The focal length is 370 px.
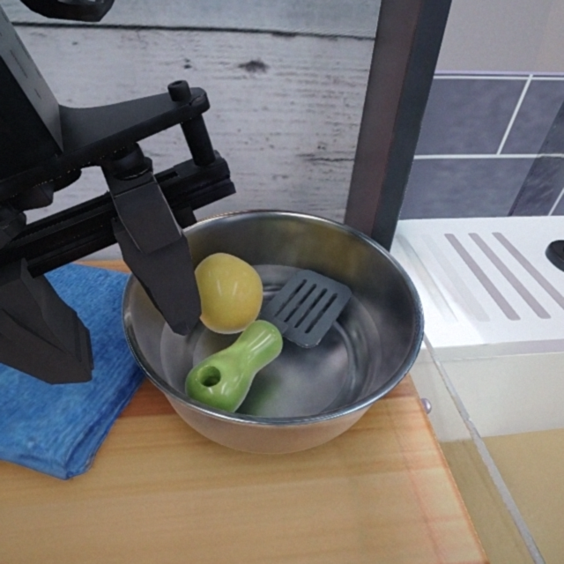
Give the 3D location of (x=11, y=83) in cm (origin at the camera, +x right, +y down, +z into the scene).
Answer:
(-5.1, -3.7, 7.0)

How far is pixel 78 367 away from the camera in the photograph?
114mm

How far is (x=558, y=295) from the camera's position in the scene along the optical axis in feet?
0.71

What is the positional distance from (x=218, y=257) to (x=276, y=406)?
2.77 inches

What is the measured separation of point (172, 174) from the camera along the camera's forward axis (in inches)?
4.13

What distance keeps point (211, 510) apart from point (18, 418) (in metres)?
0.08

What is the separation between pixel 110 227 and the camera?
10.3cm

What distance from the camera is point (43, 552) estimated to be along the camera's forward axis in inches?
4.60

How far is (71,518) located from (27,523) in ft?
0.04

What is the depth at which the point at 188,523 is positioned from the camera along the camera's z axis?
0.12 metres

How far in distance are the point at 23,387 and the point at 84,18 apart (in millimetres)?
141

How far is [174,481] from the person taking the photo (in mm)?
134

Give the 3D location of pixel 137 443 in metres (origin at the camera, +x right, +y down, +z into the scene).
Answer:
(-0.056, 0.063, 0.144)

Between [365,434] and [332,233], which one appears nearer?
[365,434]

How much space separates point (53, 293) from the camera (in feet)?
0.38

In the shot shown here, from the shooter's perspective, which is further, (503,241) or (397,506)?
(503,241)

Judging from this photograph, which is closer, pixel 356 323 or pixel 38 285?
pixel 38 285

